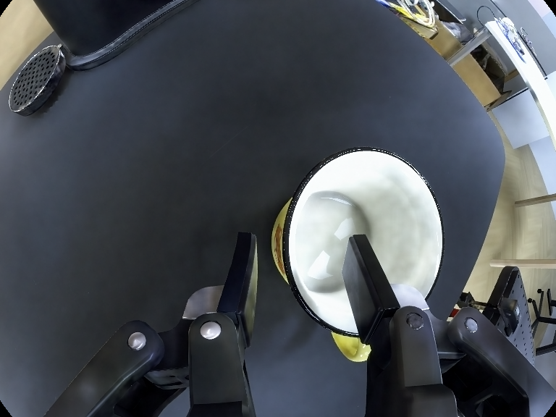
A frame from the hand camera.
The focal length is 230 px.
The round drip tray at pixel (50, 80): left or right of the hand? left
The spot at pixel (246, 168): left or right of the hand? left
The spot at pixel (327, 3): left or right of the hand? right
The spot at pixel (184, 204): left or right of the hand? left
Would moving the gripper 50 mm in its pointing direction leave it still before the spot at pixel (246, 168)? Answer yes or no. Yes.
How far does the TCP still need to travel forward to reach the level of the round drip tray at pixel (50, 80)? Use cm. 10.5
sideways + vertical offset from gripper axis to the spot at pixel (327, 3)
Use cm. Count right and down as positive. 6.0, -20.2
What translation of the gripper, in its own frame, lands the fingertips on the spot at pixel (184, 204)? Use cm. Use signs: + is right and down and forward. -8.4, 2.0, 7.9
